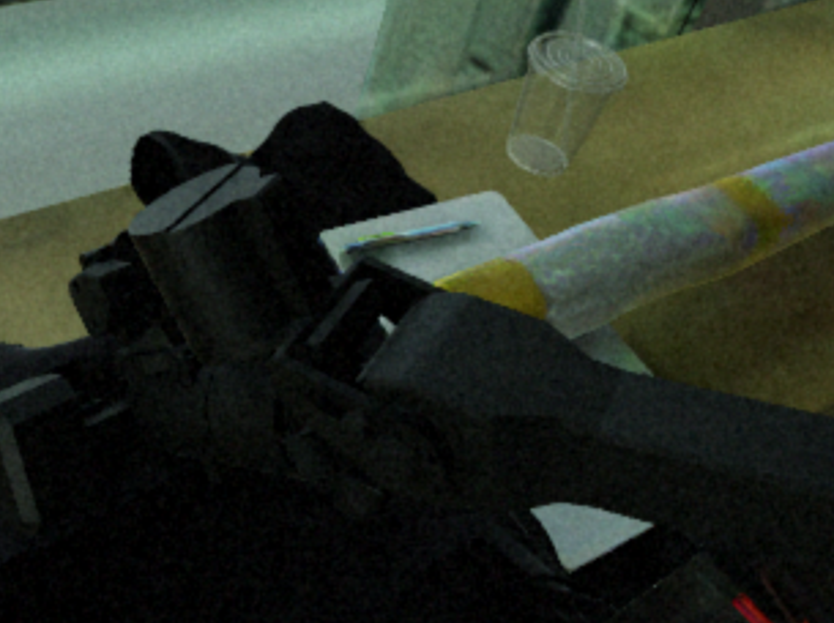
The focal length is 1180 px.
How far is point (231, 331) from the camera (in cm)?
44.9
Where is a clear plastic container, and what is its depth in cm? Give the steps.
Location: (553, 50)
Edge pixels: (527, 46), (625, 79)
Size in pixels = √((625 - 527)² + (79 - 46)²) = 103 px
Physical size ≈ 9.2 cm
Depth = focal length × physical size / size in pixels = 1180 × 9.2 / 103 = 105.4 cm
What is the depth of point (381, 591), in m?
0.63
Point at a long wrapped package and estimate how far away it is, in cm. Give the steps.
Location: (745, 230)
Edge pixels: (698, 188), (731, 272)
Size in pixels = √((731 - 698)² + (272 - 188)²) = 90 px
Physical size ≈ 7.5 cm
Depth = focal length × physical size / size in pixels = 1180 × 7.5 / 90 = 98.3 cm
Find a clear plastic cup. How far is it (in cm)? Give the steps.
Location: (542, 137)
Edge pixels: (514, 113), (584, 140)
Size in pixels = √((584 - 514)² + (140 - 113)²) = 75 px
Physical size ≈ 7.0 cm
Depth = focal length × physical size / size in pixels = 1180 × 7.0 / 75 = 110.1 cm
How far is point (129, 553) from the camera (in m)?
0.62
